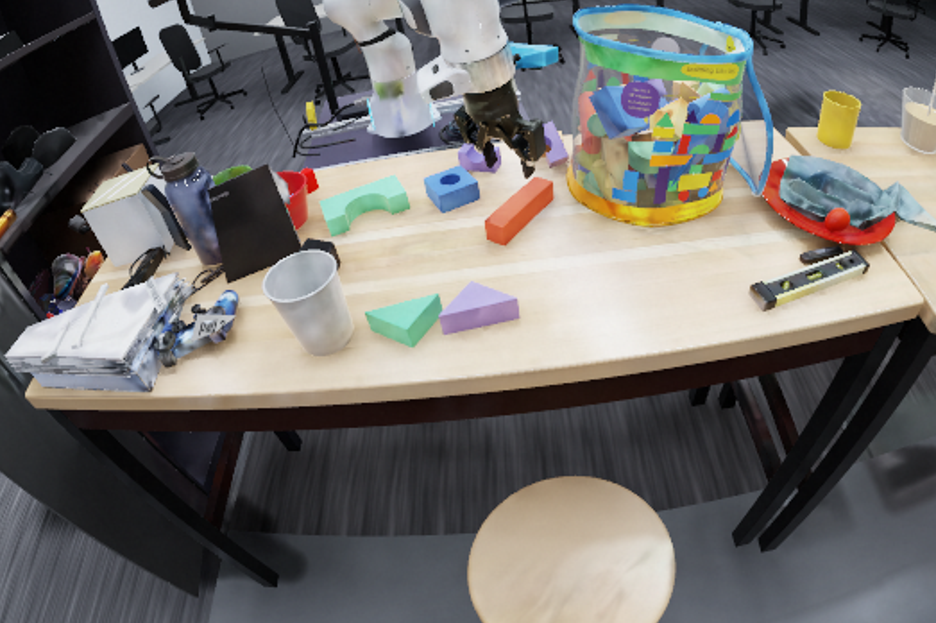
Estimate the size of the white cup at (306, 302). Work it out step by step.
Real size ~ 14.2 cm
Endpoints: (293, 254), (321, 356)
Size in pixels = sqrt((321 - 293)**2 + (356 - 254)**2) = 106 px
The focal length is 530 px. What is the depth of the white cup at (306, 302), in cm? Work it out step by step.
Distance from the camera = focal length * real size / size in pixels = 530 * 14.2 / 106 = 71.0 cm
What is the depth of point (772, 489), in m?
1.048
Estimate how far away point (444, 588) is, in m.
1.337
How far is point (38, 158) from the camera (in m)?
1.164
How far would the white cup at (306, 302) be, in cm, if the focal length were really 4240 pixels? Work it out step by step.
Distance from the camera = focal length * real size / size in pixels = 4240 * 14.2 / 106 = 568.0 cm
